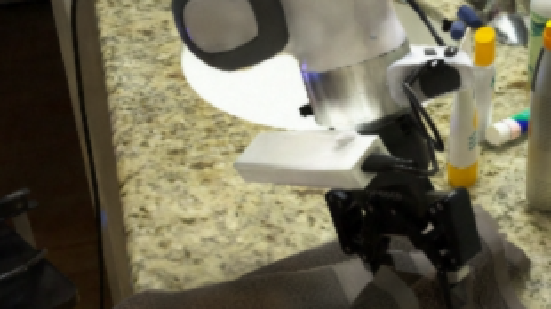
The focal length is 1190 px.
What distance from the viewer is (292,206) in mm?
1207

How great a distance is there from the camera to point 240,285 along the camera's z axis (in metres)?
1.066

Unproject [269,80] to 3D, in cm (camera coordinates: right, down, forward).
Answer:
(-0.8, -10.2, 167.6)

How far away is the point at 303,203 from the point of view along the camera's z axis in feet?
3.973

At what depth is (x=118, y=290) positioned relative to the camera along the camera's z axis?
2215 mm

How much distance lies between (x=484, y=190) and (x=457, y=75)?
32.7 cm

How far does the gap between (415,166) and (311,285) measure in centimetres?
28.3

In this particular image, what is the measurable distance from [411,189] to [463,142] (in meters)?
0.264

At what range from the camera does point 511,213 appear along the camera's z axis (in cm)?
116.5

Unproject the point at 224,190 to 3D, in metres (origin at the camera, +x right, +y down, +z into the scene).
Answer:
(-0.052, 0.038, 1.242)

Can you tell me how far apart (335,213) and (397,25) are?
0.183m

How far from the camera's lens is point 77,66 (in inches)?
74.40

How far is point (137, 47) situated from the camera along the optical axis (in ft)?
5.068

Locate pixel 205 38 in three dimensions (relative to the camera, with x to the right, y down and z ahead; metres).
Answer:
(-0.053, -0.089, 0.934)

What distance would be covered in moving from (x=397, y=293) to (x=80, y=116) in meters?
1.176

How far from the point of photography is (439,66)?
88.9 centimetres

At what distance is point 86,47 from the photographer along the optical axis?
1.945 meters

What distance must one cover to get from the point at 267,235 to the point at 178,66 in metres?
0.388
